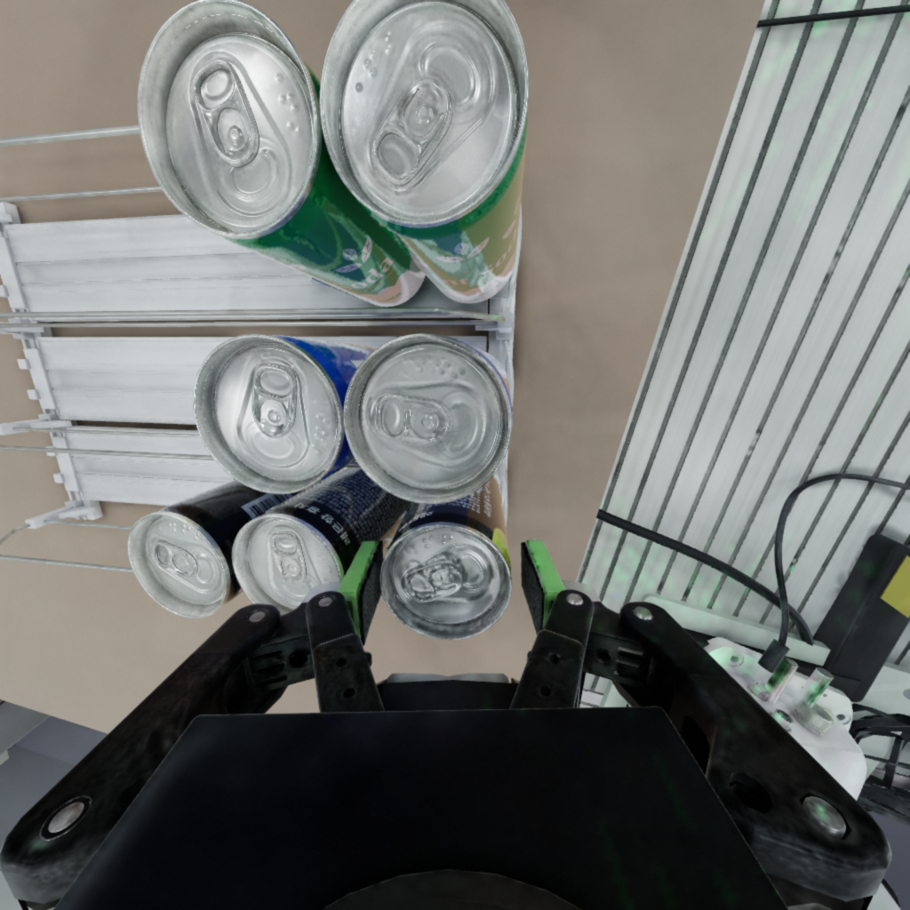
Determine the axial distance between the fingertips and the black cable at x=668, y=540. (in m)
0.164 m
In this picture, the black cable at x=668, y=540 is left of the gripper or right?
Right
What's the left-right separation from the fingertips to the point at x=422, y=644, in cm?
Left by 2.7 cm
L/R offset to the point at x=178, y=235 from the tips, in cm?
Left by 18.6 cm
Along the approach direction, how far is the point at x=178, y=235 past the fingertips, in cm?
12.2 cm
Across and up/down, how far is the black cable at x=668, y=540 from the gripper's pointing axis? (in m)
Right by 0.212 m, down by 0.085 m
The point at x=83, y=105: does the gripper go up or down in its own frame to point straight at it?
Up
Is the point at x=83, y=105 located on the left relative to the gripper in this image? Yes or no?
Yes
